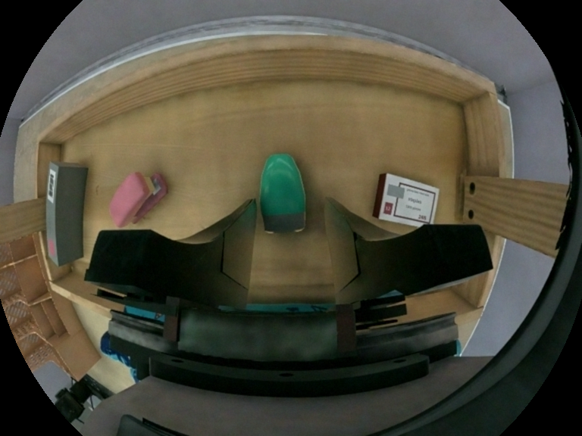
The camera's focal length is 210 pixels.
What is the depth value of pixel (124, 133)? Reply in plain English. Its depth is about 162 mm.
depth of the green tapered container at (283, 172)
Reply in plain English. I'd say 143 mm.
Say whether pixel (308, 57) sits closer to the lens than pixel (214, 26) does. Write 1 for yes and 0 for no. 1
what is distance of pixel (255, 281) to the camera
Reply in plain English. About 180 mm.
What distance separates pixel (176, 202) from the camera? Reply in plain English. Roughly 171 mm from the viewpoint.
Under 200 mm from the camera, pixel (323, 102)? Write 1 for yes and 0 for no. 1
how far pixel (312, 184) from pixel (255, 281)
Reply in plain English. ~99 mm
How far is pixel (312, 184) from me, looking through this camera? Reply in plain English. It's 166 mm away.
